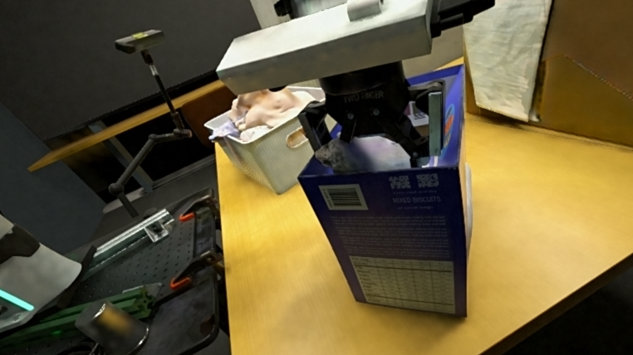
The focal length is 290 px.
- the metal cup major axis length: 4 inches.
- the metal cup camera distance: 18 inches.
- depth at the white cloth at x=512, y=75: 23 inches.
